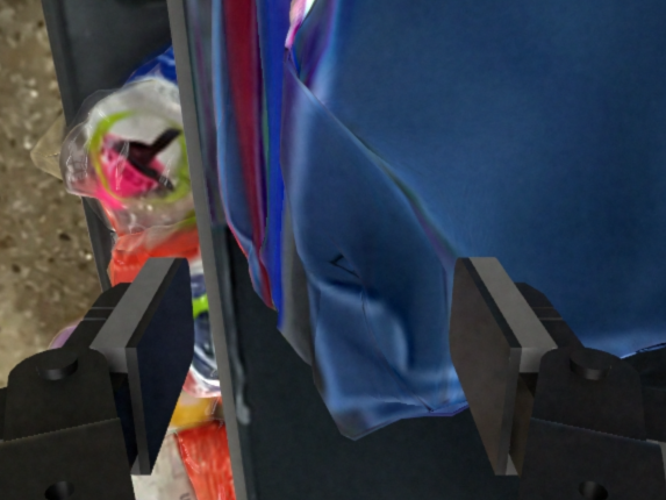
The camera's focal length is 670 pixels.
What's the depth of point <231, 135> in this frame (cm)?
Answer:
The estimated depth of point <231, 135> from the camera is 29.8 cm.
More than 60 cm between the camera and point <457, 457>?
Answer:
no
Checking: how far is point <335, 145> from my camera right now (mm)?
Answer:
From the lens, point <335, 145> is about 173 mm away.
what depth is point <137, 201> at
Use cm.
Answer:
Point <137, 201> has a depth from the camera of 63.1 cm.
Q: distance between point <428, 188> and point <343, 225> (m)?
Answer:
The estimated distance from point <343, 225> to point <428, 188> is 0.028 m.
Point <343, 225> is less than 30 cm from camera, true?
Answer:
yes
